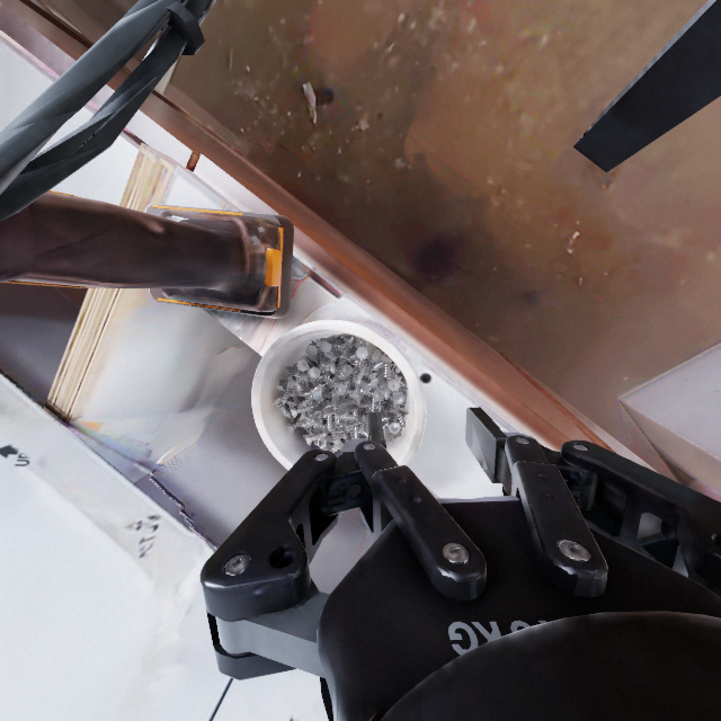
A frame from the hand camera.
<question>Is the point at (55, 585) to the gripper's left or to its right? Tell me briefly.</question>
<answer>My answer: left.</answer>
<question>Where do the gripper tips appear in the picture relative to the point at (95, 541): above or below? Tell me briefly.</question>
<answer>In the picture, the gripper tips are above the point at (95, 541).</answer>
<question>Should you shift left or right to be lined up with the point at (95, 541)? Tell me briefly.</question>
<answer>Left!</answer>
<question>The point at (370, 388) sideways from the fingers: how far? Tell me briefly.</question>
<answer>Roughly 28 mm to the left.</answer>
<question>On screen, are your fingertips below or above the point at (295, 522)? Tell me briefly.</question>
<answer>The fingertips appear above the point at (295, 522) in the 2D image.</answer>
